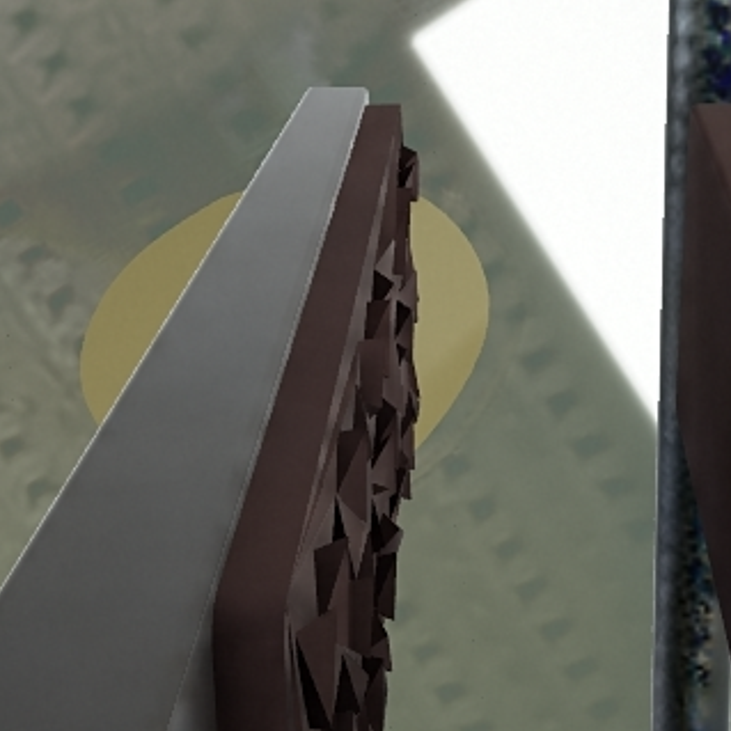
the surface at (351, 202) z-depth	8 centimetres
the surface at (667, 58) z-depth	11 centimetres
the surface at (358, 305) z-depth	7 centimetres
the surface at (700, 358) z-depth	9 centimetres
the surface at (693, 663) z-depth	12 centimetres
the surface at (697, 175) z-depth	9 centimetres
